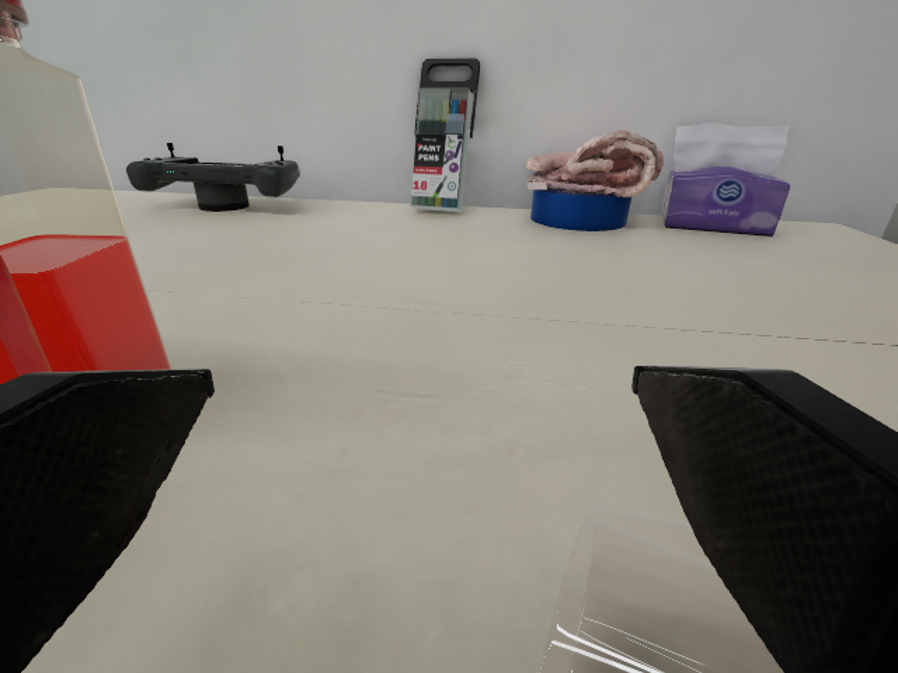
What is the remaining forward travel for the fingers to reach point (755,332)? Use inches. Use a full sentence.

The gripper's remaining advance to be level with point (755,332) is 7.3 inches.

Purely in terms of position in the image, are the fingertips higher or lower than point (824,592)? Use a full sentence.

In the image, the fingertips appear higher than point (824,592).

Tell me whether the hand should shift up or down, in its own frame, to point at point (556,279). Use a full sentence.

To aim directly at point (556,279), the end effector must shift, in its own frame, down.

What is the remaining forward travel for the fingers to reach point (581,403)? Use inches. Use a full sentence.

The gripper's remaining advance to be level with point (581,403) is 4.2 inches.

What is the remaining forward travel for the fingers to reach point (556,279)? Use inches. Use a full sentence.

The gripper's remaining advance to be level with point (556,279) is 11.1 inches.

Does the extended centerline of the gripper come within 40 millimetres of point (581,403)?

nope

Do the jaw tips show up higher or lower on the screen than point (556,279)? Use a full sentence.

In the shot, the jaw tips appear lower than point (556,279).

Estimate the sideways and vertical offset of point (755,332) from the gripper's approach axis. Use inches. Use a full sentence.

In the gripper's own frame, pointing the fingers straight at point (755,332) calls for a shift of 7.9 inches right and 2.2 inches down.

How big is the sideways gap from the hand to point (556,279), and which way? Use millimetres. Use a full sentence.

The sideways correction needed to align the end effector with point (556,279) is 95 millimetres right.

